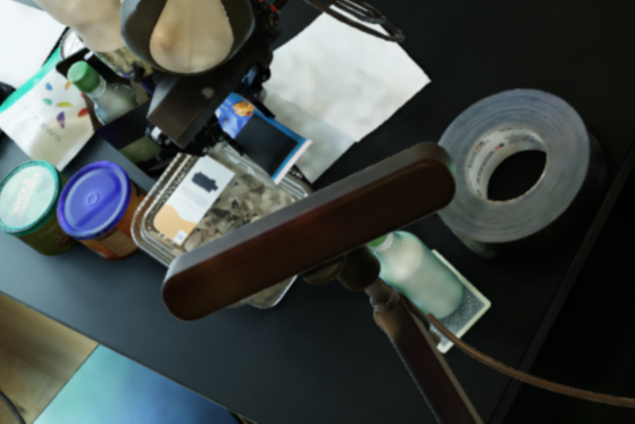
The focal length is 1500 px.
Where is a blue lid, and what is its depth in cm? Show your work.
Position in the image: (91, 215)
Endpoints: (64, 230), (124, 170)
Apparent span = sqrt((124 - 64)**2 + (230 - 170)**2) = 85 px
True span ~ 8.8 cm
Distance = focal length * true span / apparent span = 1500 * 8.8 / 85 = 155.3 cm
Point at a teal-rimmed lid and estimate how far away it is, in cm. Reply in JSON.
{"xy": [22, 201], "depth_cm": 160.3}
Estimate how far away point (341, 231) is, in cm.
79.8
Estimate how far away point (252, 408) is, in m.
1.430
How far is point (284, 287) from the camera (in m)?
1.465
